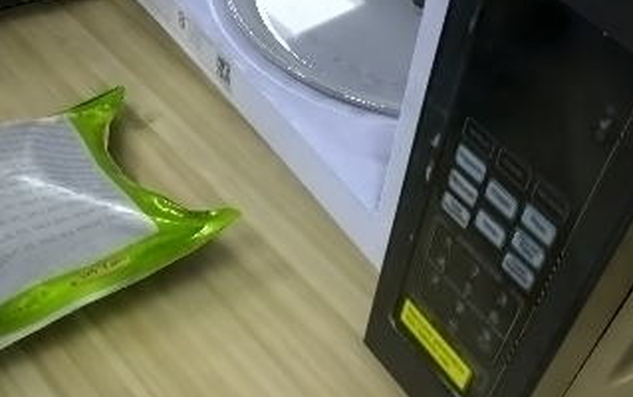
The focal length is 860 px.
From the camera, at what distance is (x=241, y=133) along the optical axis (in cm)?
51.5

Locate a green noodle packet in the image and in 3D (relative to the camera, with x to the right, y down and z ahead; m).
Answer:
[8, 213], at (-0.140, 0.006, 0.382)

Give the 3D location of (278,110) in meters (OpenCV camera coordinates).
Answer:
(-0.020, -0.046, 0.459)

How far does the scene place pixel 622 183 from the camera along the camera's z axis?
0.238 meters

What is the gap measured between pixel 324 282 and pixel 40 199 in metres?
0.148

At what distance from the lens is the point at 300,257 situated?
454 mm

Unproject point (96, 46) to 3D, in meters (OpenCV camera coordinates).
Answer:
(-0.143, -0.098, 0.559)

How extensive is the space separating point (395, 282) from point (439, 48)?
11.0 cm

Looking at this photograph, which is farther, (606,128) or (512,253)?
(512,253)

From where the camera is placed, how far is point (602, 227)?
250 millimetres

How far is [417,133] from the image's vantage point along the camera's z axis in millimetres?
306

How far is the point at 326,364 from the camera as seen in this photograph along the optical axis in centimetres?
40.9

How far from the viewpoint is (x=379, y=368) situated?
411mm

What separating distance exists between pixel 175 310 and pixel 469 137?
0.196 m

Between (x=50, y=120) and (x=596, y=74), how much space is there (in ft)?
1.017

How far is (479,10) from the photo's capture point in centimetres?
26.1

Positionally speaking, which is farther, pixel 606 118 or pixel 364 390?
pixel 364 390

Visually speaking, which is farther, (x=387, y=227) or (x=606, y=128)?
(x=387, y=227)
